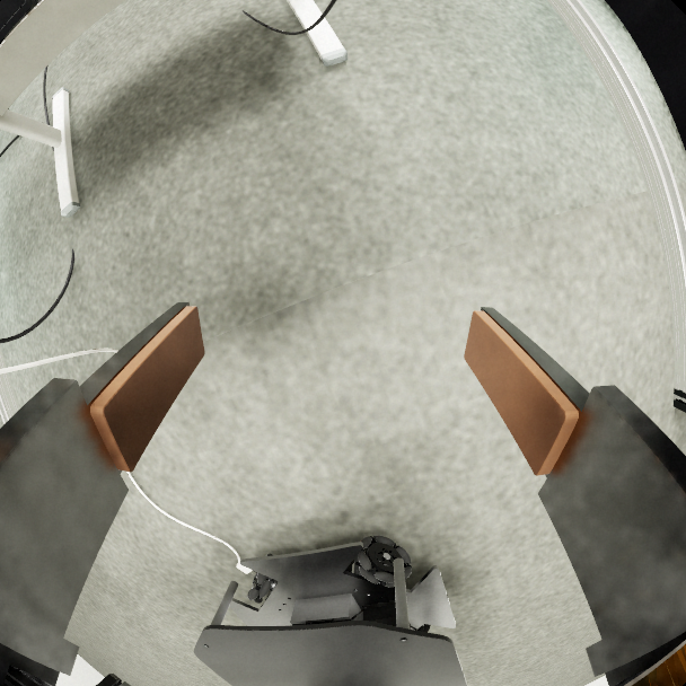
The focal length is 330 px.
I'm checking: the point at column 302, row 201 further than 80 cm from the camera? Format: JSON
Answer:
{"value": false}
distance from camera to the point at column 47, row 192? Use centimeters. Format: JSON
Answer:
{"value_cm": 60.7}
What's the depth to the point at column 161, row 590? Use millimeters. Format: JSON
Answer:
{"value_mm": 809}
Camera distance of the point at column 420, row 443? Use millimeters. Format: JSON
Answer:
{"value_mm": 642}
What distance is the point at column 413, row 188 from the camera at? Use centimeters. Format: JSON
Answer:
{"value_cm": 56.1}
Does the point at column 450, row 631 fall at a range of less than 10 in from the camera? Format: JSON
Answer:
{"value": false}
